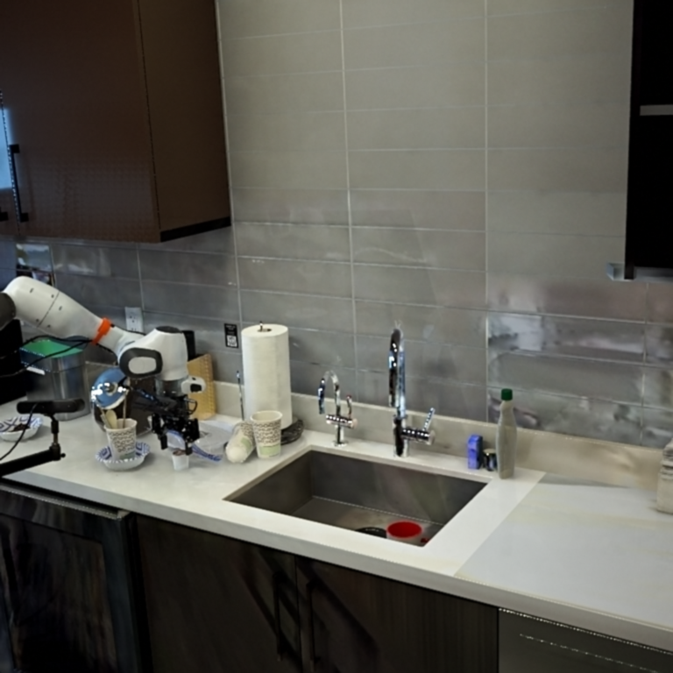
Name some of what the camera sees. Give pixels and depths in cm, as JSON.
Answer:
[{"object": "paper cup", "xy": [239, 442], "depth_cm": 253.2}, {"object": "dish soap bottle", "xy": [506, 445], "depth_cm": 233.2}]

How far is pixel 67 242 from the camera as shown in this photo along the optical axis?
10.328ft

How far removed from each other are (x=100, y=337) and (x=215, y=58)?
860mm

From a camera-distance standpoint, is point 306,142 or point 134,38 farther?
point 306,142

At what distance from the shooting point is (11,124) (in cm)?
267.0

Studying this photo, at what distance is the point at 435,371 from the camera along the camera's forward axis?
2519 millimetres

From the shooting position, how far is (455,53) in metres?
2.270

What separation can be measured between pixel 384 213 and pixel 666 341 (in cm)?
79.7

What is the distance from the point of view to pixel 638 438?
7.440 ft

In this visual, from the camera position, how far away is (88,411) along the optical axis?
300.0 centimetres

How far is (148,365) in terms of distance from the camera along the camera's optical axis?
238.5cm

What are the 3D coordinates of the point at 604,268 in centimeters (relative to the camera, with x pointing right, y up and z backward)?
(64.2, 16.3, -220.9)

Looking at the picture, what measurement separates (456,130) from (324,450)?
38.16 inches

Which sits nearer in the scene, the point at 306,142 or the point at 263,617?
the point at 263,617

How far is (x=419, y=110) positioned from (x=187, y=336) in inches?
39.61

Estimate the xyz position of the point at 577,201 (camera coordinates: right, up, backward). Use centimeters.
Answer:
(57.7, 32.1, -220.2)

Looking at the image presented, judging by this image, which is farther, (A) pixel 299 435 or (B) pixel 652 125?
(A) pixel 299 435

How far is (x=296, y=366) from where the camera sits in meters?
2.765
